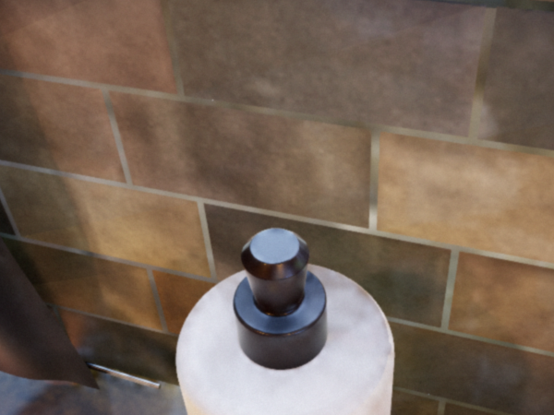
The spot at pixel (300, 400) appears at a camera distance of 19.9 cm.
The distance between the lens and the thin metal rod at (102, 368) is 41.2 cm.
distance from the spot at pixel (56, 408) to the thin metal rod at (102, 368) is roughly 3.1 cm
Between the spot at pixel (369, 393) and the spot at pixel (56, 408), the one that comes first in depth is the spot at pixel (369, 393).
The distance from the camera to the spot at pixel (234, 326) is 21.6 cm.
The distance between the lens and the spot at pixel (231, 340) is 21.3 cm.
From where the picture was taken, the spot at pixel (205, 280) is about 33.9 cm away.
